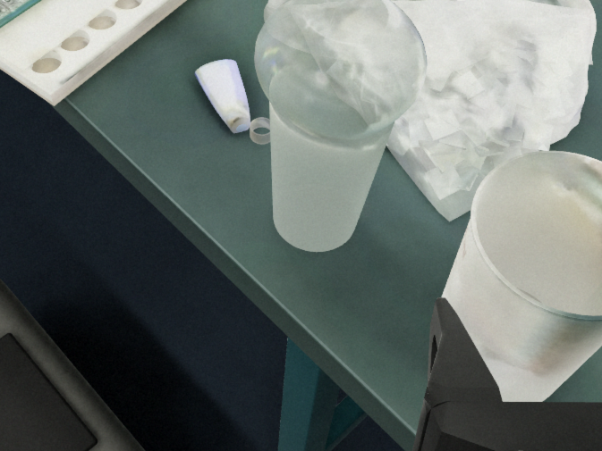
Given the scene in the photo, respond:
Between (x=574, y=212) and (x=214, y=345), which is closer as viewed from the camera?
(x=574, y=212)

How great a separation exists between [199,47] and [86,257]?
82.5 centimetres

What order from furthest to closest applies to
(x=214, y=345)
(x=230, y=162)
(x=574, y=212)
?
(x=214, y=345)
(x=230, y=162)
(x=574, y=212)

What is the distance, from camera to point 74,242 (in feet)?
4.31

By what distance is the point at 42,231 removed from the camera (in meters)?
1.32

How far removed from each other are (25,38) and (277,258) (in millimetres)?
245

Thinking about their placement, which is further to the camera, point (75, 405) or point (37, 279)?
point (37, 279)

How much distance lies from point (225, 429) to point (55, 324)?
0.33m

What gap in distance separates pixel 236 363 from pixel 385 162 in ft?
2.52

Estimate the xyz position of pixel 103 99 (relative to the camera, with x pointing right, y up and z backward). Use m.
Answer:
(-0.136, 0.087, -0.520)

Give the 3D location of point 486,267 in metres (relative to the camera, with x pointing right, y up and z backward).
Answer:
(0.079, -0.018, -0.326)

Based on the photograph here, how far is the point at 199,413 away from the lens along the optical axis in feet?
3.80

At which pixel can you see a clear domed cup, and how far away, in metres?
(330, 121), 0.341 metres

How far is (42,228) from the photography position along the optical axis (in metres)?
1.33

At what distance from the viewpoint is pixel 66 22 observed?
0.54 m

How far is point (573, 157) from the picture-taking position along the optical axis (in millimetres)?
355

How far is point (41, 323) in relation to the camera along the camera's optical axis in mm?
1227

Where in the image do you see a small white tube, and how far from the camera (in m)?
(230, 96), 0.506 m

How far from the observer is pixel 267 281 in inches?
17.62
